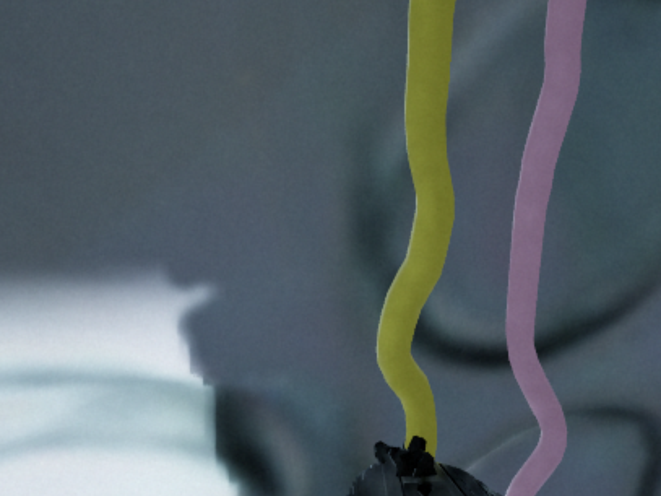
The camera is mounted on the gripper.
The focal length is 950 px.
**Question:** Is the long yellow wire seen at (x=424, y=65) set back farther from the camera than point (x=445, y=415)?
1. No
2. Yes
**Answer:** 1

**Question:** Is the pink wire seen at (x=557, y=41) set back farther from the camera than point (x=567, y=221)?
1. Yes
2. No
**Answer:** 2

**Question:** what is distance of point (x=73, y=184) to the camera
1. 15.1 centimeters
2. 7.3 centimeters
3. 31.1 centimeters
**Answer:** 2

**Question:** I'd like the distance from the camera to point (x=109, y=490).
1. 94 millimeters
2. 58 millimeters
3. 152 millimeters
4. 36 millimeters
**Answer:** 1

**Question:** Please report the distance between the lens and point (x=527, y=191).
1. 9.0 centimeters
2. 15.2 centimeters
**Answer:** 1

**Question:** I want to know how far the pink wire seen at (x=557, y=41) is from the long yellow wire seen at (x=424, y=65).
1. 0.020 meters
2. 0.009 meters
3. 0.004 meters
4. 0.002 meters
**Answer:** 1

